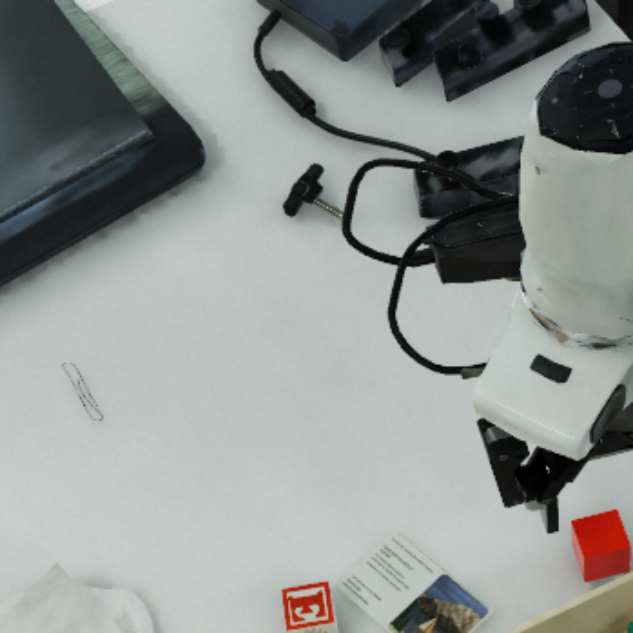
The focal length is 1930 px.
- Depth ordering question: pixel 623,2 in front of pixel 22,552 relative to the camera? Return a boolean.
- false
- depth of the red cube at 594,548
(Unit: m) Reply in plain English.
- About 1.16 meters from the camera.
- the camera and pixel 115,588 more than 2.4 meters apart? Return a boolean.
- false
